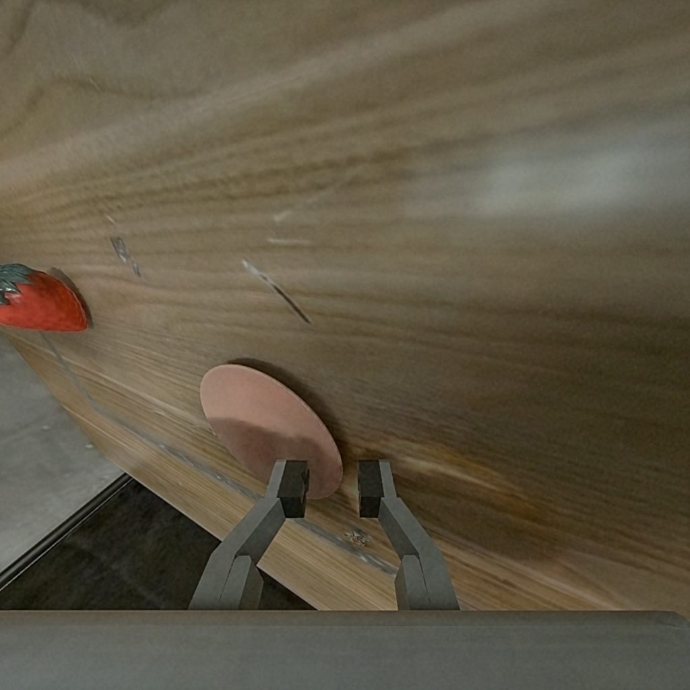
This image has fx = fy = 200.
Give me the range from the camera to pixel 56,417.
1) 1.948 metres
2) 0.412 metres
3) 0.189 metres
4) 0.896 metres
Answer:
2
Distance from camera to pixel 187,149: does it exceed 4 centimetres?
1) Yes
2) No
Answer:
1
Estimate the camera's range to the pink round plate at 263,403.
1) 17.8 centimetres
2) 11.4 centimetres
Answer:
2
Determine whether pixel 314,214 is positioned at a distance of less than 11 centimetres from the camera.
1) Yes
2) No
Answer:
1
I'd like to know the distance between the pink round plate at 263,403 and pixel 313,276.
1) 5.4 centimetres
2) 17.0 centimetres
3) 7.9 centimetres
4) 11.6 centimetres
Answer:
3
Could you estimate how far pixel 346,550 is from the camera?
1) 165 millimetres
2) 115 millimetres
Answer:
1
